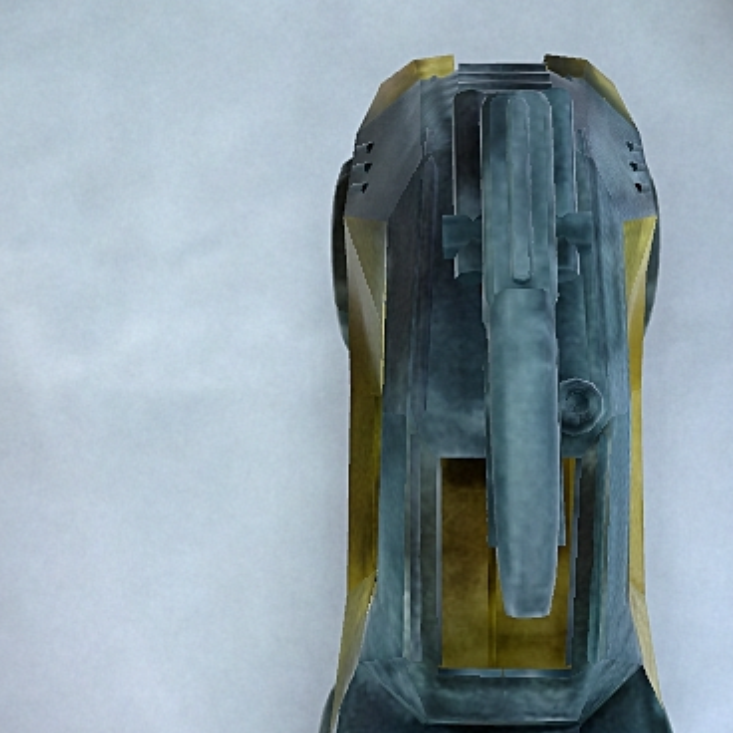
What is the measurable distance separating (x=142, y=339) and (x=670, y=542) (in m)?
0.138

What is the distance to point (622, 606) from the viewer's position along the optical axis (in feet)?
0.328

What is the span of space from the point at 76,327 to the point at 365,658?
4.85 inches

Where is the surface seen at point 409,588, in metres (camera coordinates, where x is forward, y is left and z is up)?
(0.099, -0.006, -0.031)

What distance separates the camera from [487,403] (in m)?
0.079

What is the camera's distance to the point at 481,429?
0.094 meters

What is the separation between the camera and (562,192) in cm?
8.4

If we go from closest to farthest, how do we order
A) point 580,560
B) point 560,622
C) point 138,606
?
point 580,560, point 560,622, point 138,606

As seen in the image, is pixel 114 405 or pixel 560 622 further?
pixel 114 405

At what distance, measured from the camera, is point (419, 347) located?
98 mm

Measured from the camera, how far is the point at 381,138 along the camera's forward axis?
0.427ft

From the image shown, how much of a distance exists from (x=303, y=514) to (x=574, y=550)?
9.0 centimetres

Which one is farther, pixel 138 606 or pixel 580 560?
pixel 138 606

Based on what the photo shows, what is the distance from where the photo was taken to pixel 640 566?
0.125m

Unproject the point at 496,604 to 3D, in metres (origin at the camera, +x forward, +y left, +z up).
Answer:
(0.147, -0.028, -0.051)

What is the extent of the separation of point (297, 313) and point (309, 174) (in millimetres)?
38

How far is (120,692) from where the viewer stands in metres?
0.167
